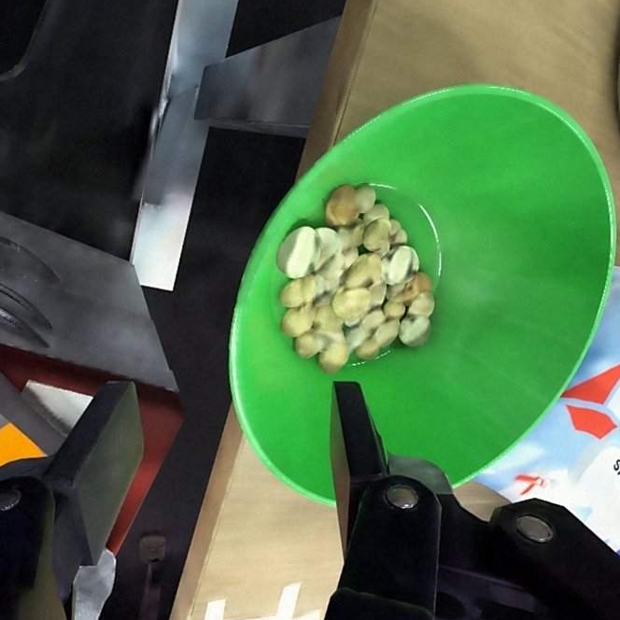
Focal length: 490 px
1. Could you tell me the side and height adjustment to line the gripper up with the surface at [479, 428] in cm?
10.2 to the right and 6.2 down
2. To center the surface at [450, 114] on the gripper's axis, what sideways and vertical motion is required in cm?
6.7 to the right and 6.9 up
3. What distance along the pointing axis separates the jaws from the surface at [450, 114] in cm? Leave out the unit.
6.8
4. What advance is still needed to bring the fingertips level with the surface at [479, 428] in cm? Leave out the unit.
8.0
